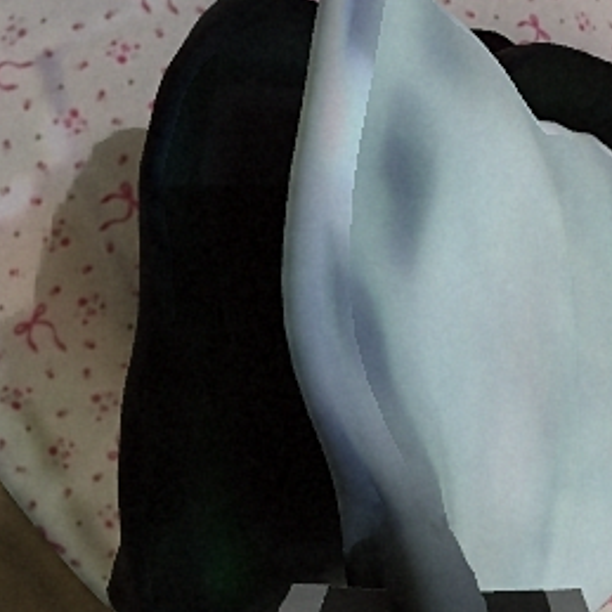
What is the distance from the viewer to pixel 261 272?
0.225m

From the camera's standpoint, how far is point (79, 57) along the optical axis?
0.364m

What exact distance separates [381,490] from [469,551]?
3.7cm

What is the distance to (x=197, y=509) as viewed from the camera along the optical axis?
22.4 cm

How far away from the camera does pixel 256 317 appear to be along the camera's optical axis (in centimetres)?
22.6

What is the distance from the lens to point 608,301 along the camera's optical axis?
0.216m

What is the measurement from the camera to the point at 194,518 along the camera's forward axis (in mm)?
224

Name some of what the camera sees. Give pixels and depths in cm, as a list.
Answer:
- folded light blue shirt [530,417]: 14.3 cm

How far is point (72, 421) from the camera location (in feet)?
1.245

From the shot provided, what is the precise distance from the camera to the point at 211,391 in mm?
224

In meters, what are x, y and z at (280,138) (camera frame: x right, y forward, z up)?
(-0.009, 0.221, 0.054)

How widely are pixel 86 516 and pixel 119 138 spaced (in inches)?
8.40

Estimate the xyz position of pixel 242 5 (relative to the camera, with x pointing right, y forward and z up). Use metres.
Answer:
(-0.025, 0.221, 0.100)
